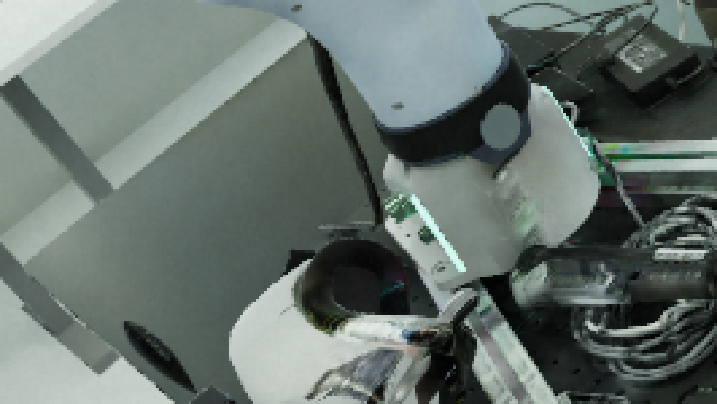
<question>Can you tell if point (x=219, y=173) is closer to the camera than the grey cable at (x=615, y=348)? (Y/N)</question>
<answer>N</answer>
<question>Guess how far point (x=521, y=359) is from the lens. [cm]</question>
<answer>roughly 79.8 cm</answer>
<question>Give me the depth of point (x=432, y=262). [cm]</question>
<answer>roughly 94.1 cm</answer>
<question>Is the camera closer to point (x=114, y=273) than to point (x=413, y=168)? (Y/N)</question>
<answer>N</answer>
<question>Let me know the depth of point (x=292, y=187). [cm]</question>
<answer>roughly 137.6 cm</answer>
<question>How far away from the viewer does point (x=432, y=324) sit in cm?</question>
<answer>roughly 73.5 cm</answer>
